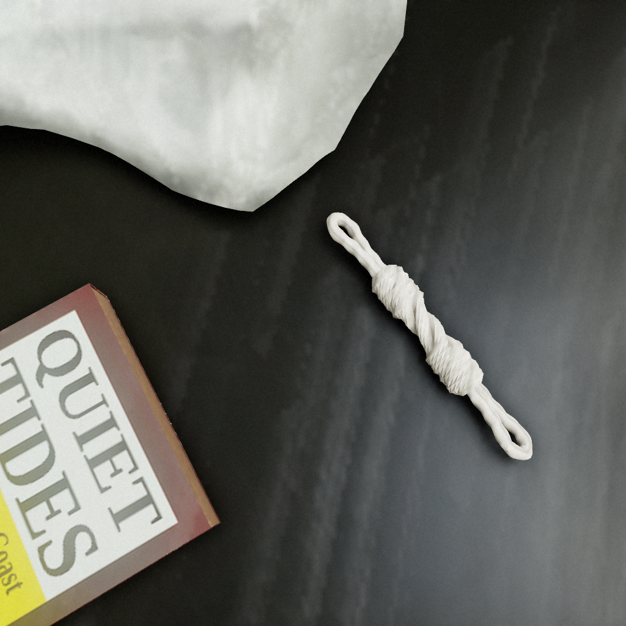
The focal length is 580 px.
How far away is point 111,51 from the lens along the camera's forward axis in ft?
0.760

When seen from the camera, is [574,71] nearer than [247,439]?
No

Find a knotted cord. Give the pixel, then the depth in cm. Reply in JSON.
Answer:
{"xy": [450, 351], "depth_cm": 22.3}

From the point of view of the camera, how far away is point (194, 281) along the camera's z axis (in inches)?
9.83

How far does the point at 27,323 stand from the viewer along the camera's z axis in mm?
225

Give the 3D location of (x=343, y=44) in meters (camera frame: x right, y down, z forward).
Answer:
(0.012, -0.105, 0.229)

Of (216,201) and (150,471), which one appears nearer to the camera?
(150,471)

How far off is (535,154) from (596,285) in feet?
0.211

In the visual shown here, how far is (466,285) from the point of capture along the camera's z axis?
0.808ft

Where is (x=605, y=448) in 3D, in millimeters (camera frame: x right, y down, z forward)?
(114, 53, 228)

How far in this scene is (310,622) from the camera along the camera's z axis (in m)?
0.215

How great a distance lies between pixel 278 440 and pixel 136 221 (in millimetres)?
114

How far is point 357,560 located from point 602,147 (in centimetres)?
20.5

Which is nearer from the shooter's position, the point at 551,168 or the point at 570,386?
the point at 570,386

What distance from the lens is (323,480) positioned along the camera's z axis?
0.747 feet

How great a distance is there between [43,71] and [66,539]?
18.2 cm

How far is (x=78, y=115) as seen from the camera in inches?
9.66

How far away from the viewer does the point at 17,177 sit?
26.5cm
